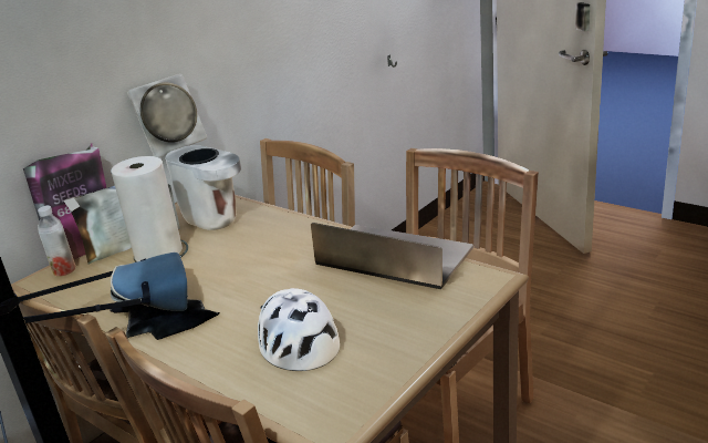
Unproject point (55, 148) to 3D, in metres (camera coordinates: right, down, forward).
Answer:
(-0.882, -0.214, 2.094)

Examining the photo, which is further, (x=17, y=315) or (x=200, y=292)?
(x=200, y=292)

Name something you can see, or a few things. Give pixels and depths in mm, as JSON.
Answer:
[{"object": "square panel", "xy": [173, 132], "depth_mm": 2276}, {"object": "white helmet", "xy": [299, 336], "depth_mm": 1549}, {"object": "plastic bottle", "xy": [54, 238], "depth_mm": 2024}, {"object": "gray laptop", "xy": [426, 261], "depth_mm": 1792}, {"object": "wooden chair", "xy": [245, 423], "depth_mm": 1333}]

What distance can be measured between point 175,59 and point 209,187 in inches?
19.58

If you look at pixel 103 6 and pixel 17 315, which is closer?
pixel 17 315

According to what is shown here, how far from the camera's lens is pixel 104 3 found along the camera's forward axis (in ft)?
6.939

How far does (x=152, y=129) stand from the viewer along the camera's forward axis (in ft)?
7.332

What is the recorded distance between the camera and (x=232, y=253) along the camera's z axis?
2.102 m

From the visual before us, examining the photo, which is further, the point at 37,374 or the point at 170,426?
the point at 170,426

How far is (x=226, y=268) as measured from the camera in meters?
2.023

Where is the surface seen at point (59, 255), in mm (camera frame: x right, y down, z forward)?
(-853, 98, 2048)

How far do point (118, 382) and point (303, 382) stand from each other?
53.4 cm

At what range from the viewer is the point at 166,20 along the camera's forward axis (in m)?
2.294

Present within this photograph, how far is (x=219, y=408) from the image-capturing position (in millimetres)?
1361

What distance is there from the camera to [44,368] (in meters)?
2.095

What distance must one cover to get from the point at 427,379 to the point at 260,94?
1.509m

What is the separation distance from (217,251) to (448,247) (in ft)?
2.259

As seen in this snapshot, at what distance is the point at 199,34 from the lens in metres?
2.407
